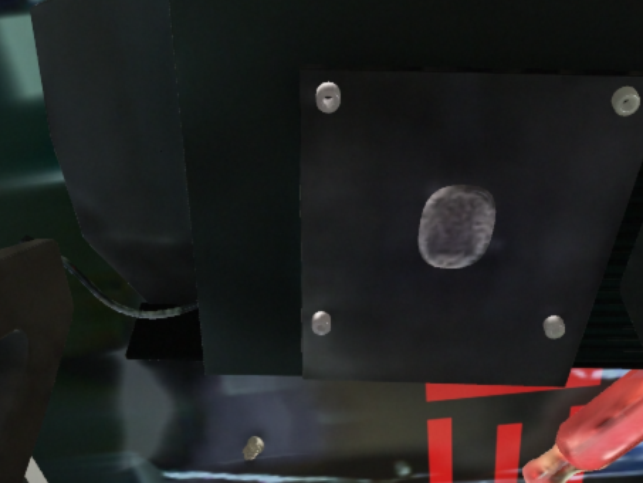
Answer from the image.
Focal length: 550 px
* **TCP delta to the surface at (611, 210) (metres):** right by 0.045 / up by 0.005 / forward by 0.009
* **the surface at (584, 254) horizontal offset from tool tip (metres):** right by 0.043
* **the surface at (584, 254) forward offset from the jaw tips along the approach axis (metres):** 0.009
